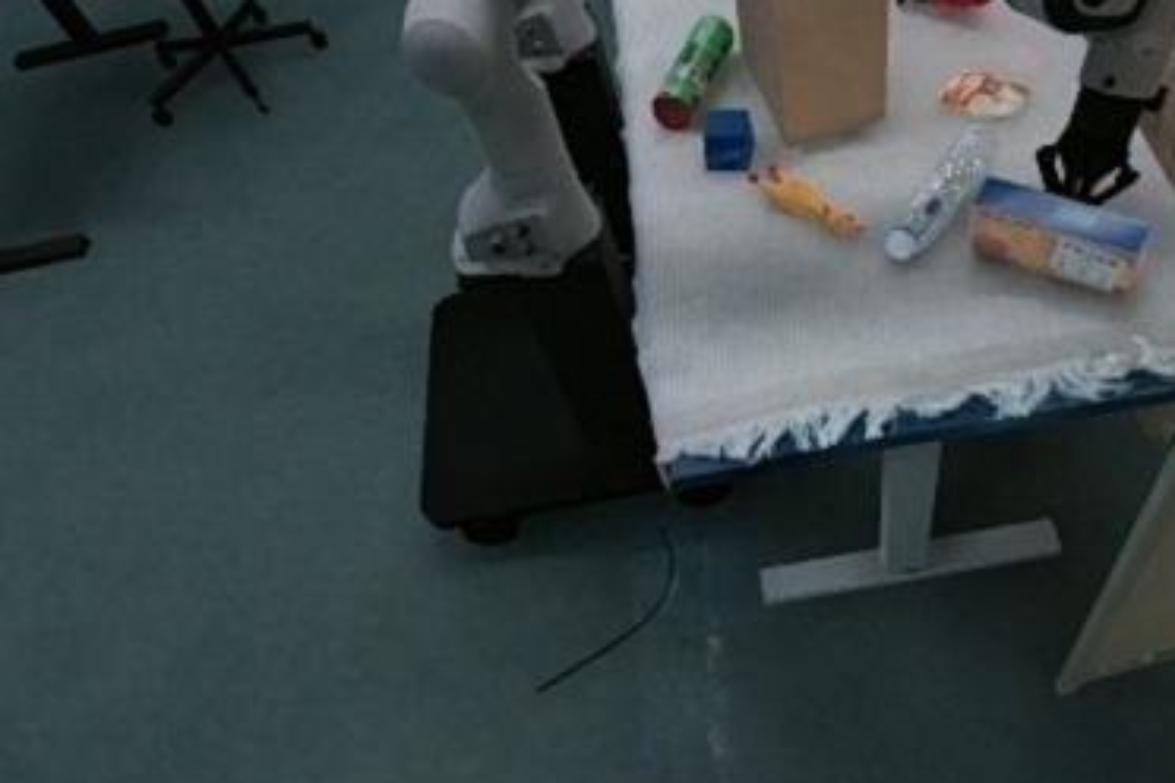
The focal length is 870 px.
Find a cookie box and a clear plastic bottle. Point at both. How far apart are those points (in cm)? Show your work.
Cookie box: at (1094, 257), depth ≈ 103.3 cm
Clear plastic bottle: at (923, 222), depth ≈ 112.1 cm
Difference in the image plane ≈ 19.4 cm
Depth difference = 112.1 - 103.3 = 8.8 cm
Distance = √(difference in the image plane² + depth difference²) = √(19.4² + 8.8²) = 21.3 cm
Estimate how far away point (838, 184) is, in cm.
125.9
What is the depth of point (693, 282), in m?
1.20
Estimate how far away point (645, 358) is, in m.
1.15
